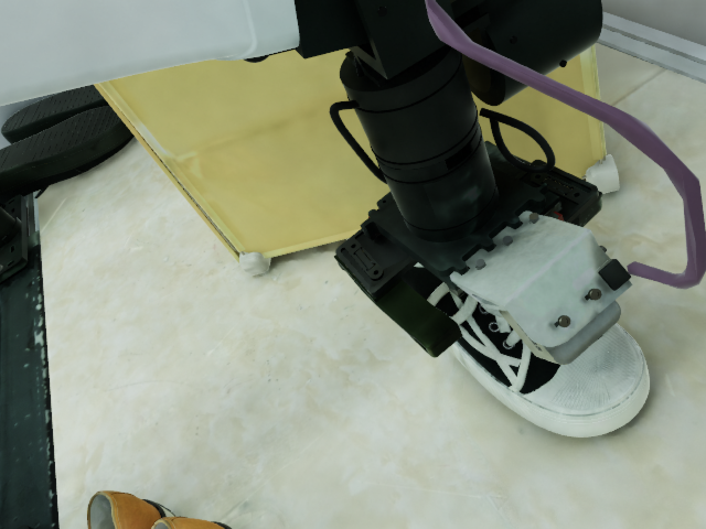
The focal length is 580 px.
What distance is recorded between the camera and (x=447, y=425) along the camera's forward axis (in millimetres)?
424

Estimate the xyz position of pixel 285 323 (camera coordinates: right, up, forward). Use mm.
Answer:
(-64, -56, 553)

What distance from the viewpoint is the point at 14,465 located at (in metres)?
0.58

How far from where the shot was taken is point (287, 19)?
0.701ft

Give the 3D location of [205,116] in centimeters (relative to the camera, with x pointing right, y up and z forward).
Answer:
(-11.8, 11.9, 47.4)

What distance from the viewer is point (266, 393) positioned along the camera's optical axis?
0.51 metres

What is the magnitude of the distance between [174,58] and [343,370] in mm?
327

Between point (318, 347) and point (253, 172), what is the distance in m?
0.17

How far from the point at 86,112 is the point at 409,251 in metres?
0.81

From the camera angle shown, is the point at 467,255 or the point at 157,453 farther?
the point at 157,453

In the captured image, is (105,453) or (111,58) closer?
(111,58)

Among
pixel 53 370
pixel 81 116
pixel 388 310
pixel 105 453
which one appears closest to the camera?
pixel 388 310

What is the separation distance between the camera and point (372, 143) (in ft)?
0.97

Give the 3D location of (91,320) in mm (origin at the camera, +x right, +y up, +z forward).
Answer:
(-299, -64, 676)

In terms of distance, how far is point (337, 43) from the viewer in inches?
8.91

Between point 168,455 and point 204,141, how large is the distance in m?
0.27

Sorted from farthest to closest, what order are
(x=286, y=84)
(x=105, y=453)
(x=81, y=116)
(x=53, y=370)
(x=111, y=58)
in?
(x=81, y=116), (x=53, y=370), (x=105, y=453), (x=286, y=84), (x=111, y=58)

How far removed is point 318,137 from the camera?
1.588 ft

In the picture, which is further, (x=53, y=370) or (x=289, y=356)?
(x=53, y=370)

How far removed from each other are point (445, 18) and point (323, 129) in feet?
1.07

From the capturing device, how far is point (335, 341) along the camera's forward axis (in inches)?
20.30

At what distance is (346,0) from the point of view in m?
0.22

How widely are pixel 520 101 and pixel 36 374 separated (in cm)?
57.6
